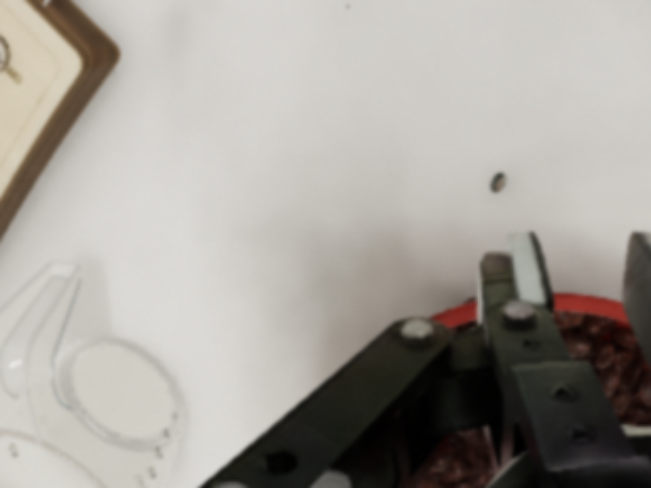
Determine whether point (3,252) is positioned farther from the camera than the clear plastic pitcher at pixel (113,425). (yes/no)
Yes
How far is point (184,197) from where the picture was taken? Round it.
About 0.27 m
Which of the two, point (299,258) or point (64,60), is further from the camera?
Point (299,258)
What is the distance between the camera and point (368,231)? Round it.
About 0.26 m
In this image, is point (594,62) over 0.1 m away from the camera? (yes/no)
Yes
